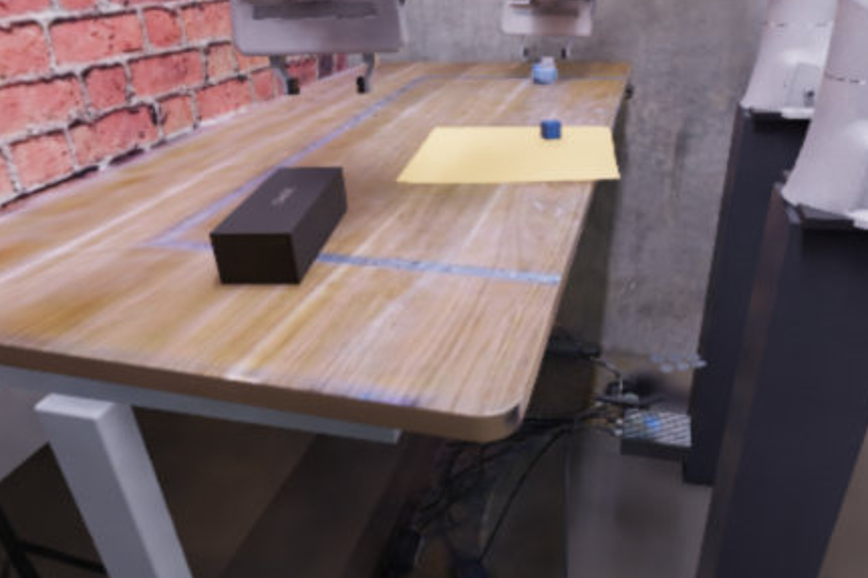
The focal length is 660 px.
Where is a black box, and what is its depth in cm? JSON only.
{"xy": [260, 242], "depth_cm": 62.2}
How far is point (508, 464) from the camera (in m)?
1.66
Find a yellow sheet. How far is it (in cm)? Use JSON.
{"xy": [500, 160], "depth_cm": 97.9}
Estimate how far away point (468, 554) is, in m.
1.42
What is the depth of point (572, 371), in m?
2.00
